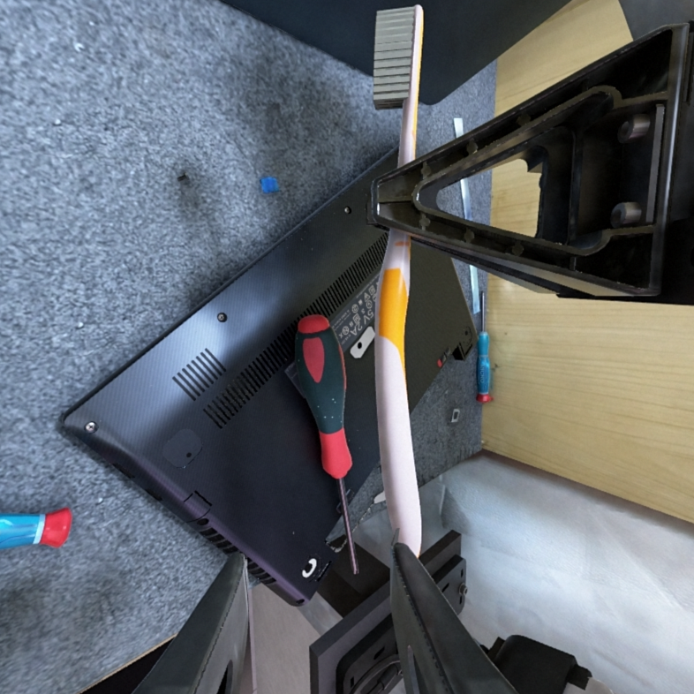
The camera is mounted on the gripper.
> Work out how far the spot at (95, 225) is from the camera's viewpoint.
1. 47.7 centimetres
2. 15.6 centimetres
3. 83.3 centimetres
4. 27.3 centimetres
2
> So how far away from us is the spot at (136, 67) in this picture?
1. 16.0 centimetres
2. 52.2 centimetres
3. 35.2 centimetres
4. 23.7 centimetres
1
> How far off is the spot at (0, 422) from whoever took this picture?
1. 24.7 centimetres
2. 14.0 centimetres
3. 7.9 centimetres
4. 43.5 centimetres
2
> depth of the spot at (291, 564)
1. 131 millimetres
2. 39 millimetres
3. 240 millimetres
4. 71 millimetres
3
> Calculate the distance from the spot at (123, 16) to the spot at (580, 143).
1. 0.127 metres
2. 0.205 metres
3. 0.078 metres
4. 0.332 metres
2
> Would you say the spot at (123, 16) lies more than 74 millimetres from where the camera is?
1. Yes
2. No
1
